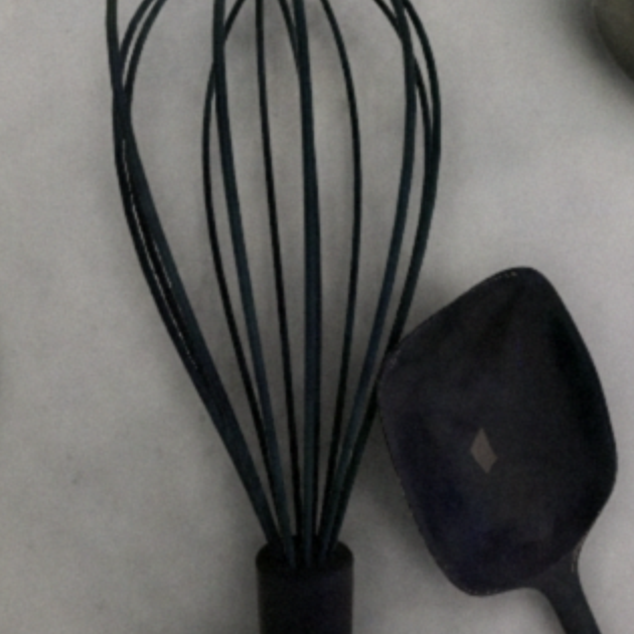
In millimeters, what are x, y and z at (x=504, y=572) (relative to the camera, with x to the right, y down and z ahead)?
(50, 64, 109)

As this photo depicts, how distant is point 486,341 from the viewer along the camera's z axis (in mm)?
96

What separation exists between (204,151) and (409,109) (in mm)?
57

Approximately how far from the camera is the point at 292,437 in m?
0.105

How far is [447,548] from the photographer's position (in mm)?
103

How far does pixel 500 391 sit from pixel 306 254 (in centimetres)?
5.9

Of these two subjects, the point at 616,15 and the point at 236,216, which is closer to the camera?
the point at 236,216

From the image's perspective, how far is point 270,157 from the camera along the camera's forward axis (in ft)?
0.376

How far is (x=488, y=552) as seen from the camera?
11.1 cm

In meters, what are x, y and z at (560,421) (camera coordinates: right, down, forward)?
(0.060, 0.024, 0.109)

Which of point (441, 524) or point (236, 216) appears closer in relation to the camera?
point (236, 216)

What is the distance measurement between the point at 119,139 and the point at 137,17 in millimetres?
29

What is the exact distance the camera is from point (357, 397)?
84 millimetres

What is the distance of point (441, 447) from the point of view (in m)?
0.104

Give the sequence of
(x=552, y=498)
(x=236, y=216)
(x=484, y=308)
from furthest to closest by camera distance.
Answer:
(x=552, y=498) > (x=484, y=308) > (x=236, y=216)

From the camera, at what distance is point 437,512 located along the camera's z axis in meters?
0.103

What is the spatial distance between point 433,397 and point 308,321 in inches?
1.43
